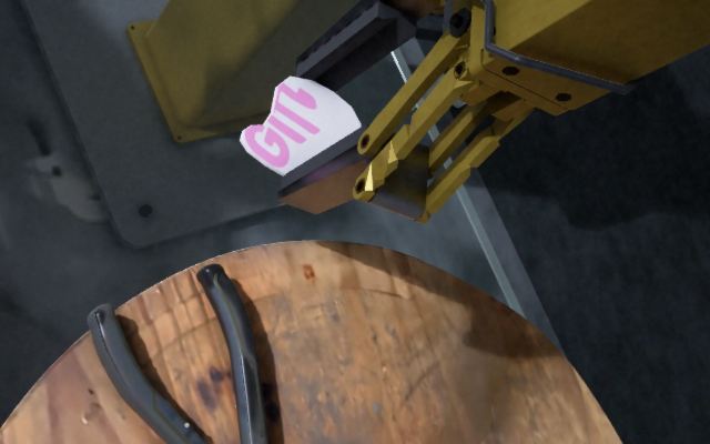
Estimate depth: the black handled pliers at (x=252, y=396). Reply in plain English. I'd say 37.7 cm.
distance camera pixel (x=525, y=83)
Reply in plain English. Its depth is about 28.3 cm.
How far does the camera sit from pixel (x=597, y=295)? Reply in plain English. Its depth is about 168.1 cm.
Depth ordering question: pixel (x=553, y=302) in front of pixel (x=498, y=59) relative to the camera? No
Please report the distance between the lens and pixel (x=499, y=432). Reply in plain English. 45.5 cm from the camera.
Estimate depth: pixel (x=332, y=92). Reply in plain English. 42.8 cm from the camera.
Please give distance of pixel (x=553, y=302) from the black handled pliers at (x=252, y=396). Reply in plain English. Just about 130.3 cm.
